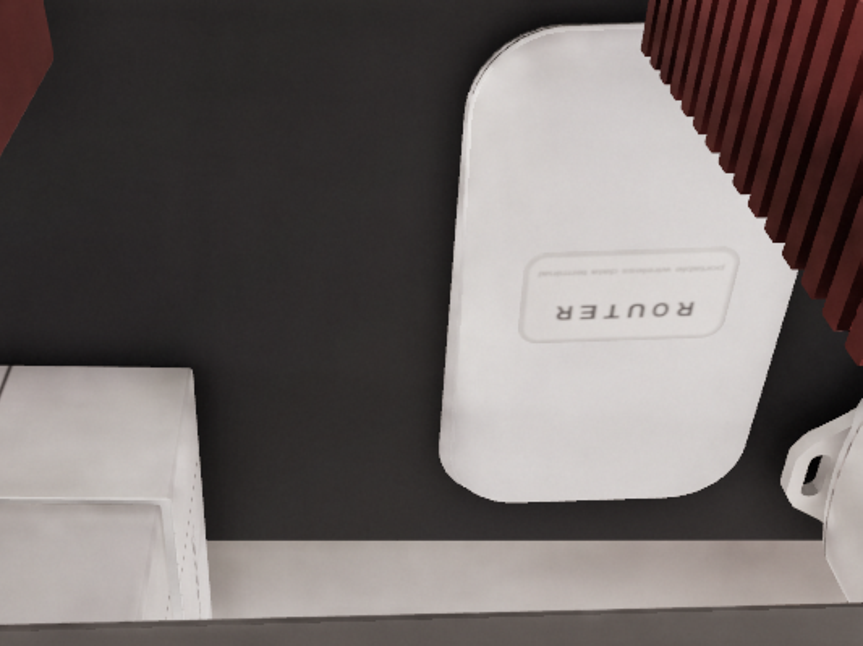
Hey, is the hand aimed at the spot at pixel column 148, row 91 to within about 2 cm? no
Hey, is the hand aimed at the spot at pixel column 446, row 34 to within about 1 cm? no
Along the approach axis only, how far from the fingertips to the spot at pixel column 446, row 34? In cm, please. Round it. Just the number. 4
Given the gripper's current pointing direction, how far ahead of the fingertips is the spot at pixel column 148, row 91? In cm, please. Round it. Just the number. 4
